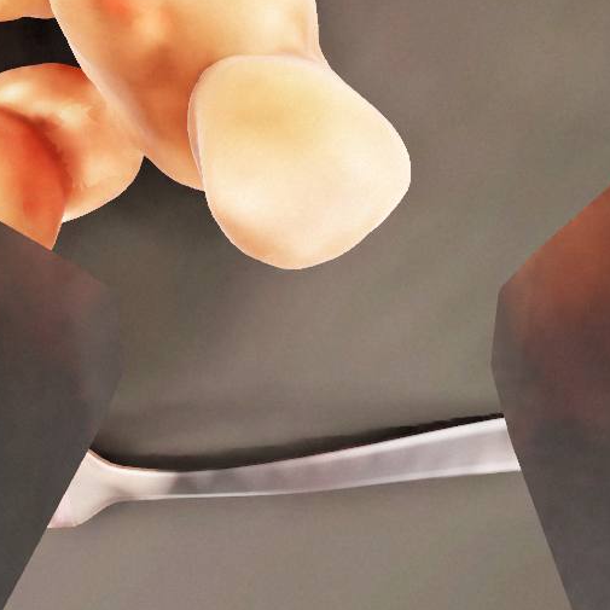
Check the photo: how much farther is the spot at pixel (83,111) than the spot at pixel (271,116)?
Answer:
Around 4.3 centimeters
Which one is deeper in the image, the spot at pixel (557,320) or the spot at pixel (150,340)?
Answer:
The spot at pixel (150,340)
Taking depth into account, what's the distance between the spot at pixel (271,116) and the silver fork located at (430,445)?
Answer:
Around 9.6 centimeters
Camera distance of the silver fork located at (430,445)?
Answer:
Around 16.1 centimeters
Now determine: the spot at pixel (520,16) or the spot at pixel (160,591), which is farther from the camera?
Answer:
The spot at pixel (160,591)
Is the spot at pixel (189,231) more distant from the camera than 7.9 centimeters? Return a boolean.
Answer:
True
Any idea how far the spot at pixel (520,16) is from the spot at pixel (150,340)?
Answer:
Around 10.3 centimeters
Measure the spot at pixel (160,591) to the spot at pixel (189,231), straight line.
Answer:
Around 8.8 centimeters
